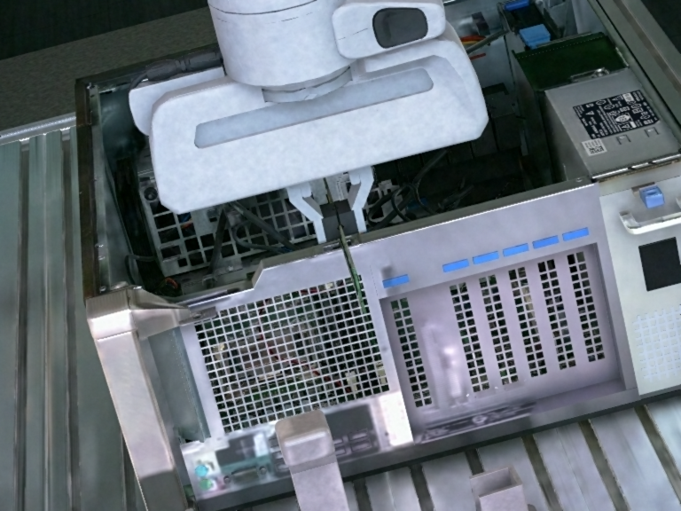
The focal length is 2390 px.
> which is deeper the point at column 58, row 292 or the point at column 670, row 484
The point at column 58, row 292
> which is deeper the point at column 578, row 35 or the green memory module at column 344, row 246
The point at column 578, row 35
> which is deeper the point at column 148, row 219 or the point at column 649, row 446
The point at column 148, row 219
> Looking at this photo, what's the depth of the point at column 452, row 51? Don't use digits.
One hundred thirty-eight centimetres
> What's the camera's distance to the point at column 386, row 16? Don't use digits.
One hundred thirty-six centimetres
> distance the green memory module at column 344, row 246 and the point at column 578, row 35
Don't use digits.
Forty-four centimetres
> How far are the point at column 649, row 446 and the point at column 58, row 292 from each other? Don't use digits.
Sixty-two centimetres
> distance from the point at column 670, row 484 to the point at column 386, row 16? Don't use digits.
Thirty-eight centimetres
